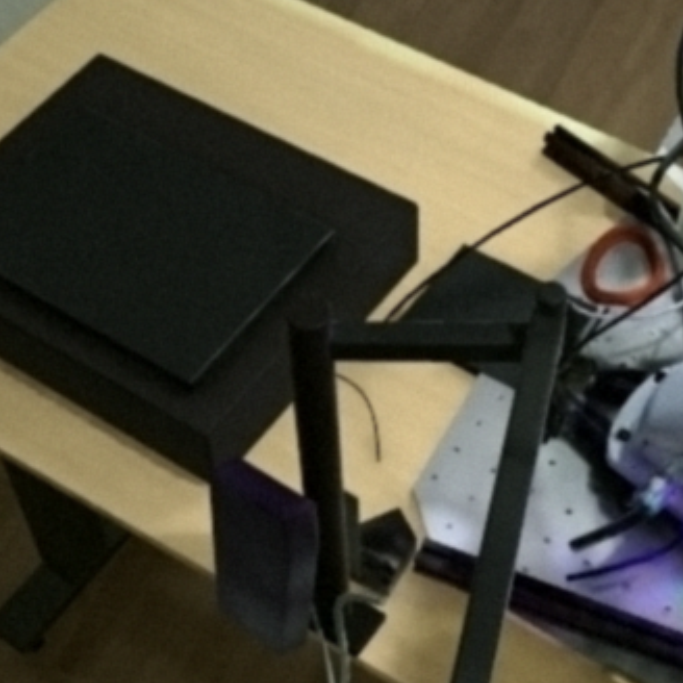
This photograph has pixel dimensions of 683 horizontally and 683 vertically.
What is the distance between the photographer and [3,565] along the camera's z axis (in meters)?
2.50

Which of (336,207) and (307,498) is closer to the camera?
(307,498)

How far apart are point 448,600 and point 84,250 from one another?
1.665 ft

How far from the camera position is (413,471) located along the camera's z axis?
59.21 inches

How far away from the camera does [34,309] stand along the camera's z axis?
1.53 m

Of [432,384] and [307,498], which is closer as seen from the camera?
[307,498]

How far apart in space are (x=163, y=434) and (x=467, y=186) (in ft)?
1.58

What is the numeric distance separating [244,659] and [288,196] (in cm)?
100.5

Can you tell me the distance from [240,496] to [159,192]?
19.65 inches

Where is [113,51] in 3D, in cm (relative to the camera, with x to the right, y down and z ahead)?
(-28.2, -35.8, 191.4)

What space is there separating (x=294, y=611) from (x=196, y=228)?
1.441 feet

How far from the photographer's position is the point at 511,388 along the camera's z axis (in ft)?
5.07

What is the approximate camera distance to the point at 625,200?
1.69m

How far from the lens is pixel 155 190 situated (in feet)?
5.25

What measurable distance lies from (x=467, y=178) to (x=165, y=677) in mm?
1025

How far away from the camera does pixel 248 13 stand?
1.94 meters

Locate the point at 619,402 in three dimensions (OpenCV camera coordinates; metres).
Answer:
(0.273, 0.061, 1.524)

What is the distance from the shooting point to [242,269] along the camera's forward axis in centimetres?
152.8

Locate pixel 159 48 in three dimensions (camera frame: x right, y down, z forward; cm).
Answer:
(-22.5, -35.9, 191.1)

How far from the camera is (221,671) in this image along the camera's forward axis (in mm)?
2365
